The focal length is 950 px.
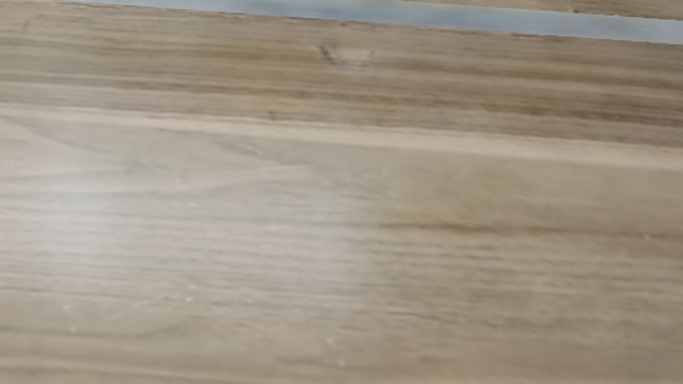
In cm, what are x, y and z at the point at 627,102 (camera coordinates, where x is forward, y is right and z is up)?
(34.8, 10.4, 3.2)

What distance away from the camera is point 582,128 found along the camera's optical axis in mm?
335

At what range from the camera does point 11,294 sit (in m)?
0.264

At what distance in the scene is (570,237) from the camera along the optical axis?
29.4 centimetres

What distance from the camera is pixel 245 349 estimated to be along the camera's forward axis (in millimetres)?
254

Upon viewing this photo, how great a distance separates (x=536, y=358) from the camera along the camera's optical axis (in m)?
0.257

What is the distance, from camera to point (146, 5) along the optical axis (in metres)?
0.378

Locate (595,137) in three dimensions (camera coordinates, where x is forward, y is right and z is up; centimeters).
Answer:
(33.2, 8.8, 1.9)

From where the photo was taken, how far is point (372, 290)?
272 millimetres

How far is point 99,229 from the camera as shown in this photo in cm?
28.5

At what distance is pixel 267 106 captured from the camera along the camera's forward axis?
335 millimetres
